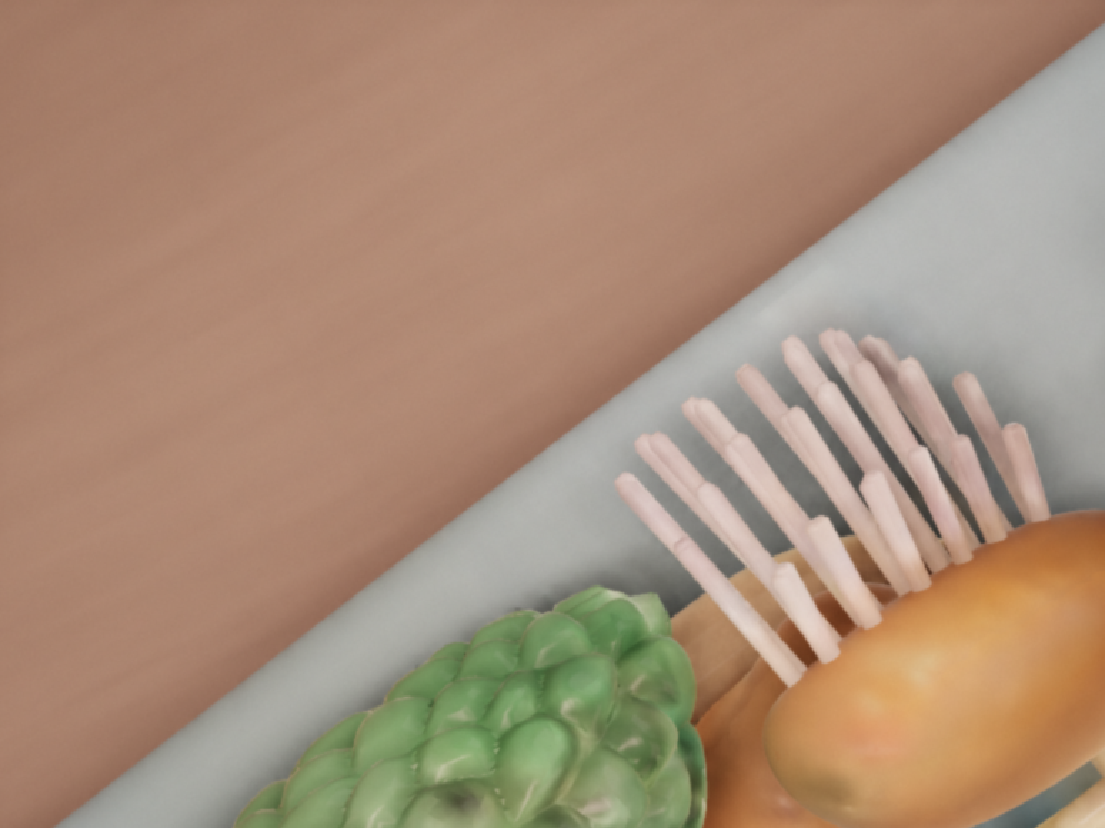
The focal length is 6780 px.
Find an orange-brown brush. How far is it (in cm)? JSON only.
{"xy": [793, 755], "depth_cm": 54.8}
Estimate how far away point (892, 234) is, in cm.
58.9
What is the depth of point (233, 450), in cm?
69.5
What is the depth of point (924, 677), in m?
0.55
